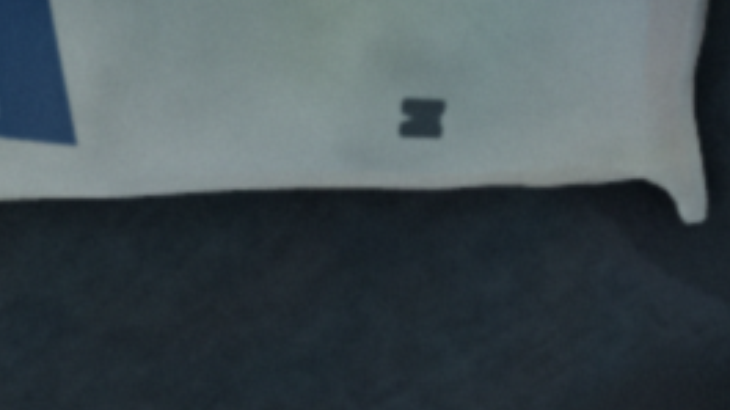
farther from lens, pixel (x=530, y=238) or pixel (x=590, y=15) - Pixel (x=530, y=238).
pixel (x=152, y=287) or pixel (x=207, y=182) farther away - Pixel (x=152, y=287).
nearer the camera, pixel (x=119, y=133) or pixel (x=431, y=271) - Pixel (x=119, y=133).
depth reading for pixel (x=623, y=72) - 19.2 cm.
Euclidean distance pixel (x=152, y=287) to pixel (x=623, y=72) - 11.3 cm.
